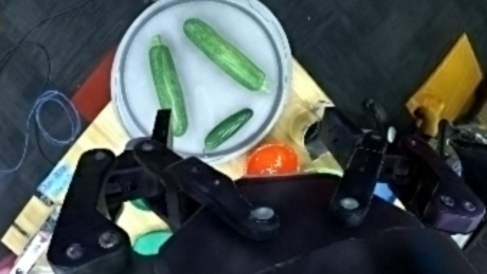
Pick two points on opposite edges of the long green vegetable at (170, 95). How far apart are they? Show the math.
True span ≈ 18.6 cm
Opposite edges: (154, 36), (181, 136)
Span in the image = √((181 - 154)² + (136 - 36)²) = 104 px
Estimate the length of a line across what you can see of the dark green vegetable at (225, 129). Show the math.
True span ≈ 10.7 cm
Opposite edges: (206, 145), (251, 109)
Span in the image = √((251 - 206)² + (145 - 109)²) = 58 px
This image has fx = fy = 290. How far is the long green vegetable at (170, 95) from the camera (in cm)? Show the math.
Distance from the camera = focal length × true span / span in the image = 290 × 18.6 / 104 = 51.9 cm
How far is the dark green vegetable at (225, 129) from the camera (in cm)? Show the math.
Distance from the camera = focal length × true span / span in the image = 290 × 10.7 / 58 = 53.5 cm
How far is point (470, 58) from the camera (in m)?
1.289
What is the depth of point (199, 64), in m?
0.538
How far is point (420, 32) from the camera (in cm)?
126.0
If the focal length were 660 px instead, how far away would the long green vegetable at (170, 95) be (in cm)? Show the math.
Distance from the camera = focal length × true span / span in the image = 660 × 18.6 / 104 = 118.0 cm
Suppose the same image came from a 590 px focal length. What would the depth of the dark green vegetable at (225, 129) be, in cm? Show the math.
Distance from the camera = focal length × true span / span in the image = 590 × 10.7 / 58 = 108.8 cm
